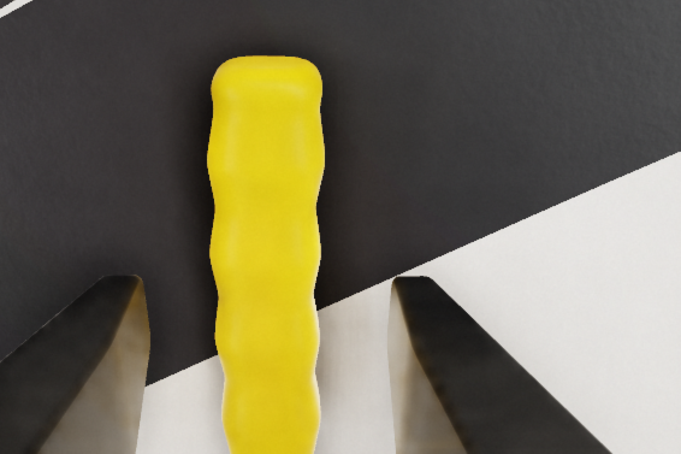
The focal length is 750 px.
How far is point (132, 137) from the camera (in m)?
0.090
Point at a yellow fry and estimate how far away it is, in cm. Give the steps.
Position in the image: (271, 320)
Edges: (209, 255), (319, 255)
Apparent size = 319 − 209 = 110 px
True size ≈ 1.2 cm
Depth = focal length × true size ÷ apparent size = 750 × 1.2 ÷ 110 = 8.2 cm
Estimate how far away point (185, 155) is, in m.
0.091
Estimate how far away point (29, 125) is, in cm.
8.9
